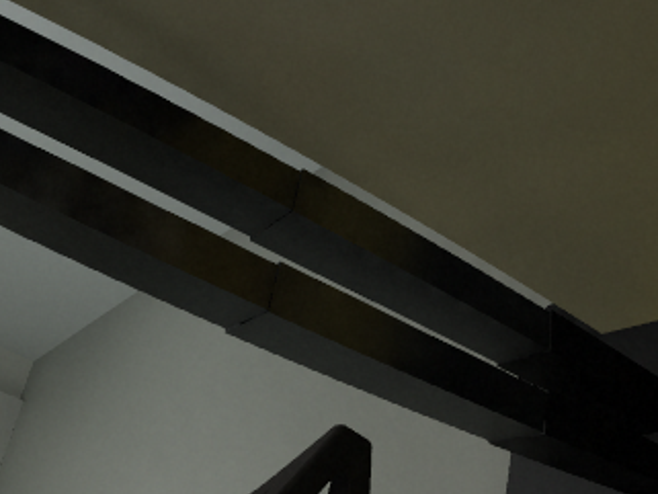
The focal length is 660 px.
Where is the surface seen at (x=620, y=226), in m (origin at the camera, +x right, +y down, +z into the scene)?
(0.104, -0.007, 0.221)

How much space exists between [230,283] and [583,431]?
453 mm

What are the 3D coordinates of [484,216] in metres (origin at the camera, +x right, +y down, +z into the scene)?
(0.057, -0.011, 0.235)

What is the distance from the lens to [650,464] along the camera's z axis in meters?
0.768

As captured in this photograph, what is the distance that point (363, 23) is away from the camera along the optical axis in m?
0.165

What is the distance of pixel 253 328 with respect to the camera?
0.542 m

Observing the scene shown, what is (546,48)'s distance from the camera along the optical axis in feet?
0.520

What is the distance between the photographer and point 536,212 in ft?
0.740

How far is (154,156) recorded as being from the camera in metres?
0.520

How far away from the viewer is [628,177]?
0.644 feet

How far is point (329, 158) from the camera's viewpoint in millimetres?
224

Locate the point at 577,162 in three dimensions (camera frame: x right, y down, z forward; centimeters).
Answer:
(7.8, -2.5, 19.7)

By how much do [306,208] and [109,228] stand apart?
0.579ft

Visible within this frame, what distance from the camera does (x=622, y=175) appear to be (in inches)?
7.73
